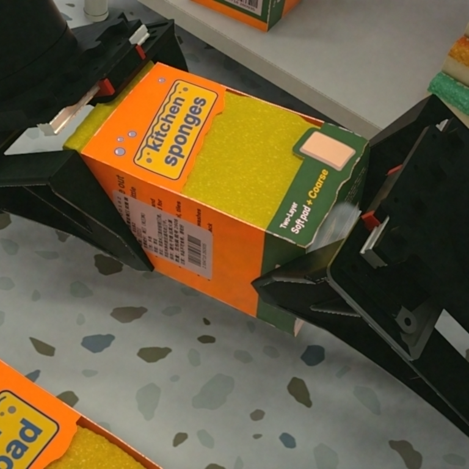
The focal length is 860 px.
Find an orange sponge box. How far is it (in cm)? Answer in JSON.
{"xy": [216, 202], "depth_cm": 37.1}
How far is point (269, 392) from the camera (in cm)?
46.6
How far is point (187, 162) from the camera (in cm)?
38.5
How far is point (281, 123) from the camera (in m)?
0.40
